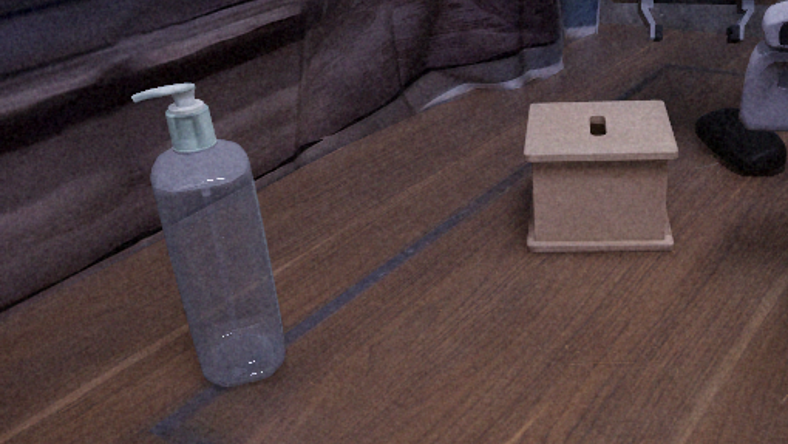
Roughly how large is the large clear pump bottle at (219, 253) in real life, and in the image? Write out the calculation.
Real span ≈ 19.4 cm
Edge pixels: (194, 151), (252, 382)
Apparent span = √((252 - 194)² + (382 - 151)²) = 238 px
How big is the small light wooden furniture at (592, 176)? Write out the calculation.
Real span ≈ 13.1 cm
Edge pixels: (533, 176), (667, 176)
Apparent span = 667 - 533 = 134 px
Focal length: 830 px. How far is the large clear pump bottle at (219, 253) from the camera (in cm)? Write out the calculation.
Distance from the camera = focal length × real span / apparent span = 830 × 19.4 / 238 = 67.7 cm
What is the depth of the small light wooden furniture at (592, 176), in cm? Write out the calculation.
Distance from the camera = focal length × real span / apparent span = 830 × 13.1 / 134 = 81.1 cm
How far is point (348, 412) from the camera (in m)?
0.651
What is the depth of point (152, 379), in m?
0.703
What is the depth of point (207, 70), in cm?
87.6
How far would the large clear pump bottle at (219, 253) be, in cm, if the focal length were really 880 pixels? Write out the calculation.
Distance from the camera = focal length × real span / apparent span = 880 × 19.4 / 238 = 71.7 cm
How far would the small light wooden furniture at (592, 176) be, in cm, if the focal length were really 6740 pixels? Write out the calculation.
Distance from the camera = focal length × real span / apparent span = 6740 × 13.1 / 134 = 658.9 cm
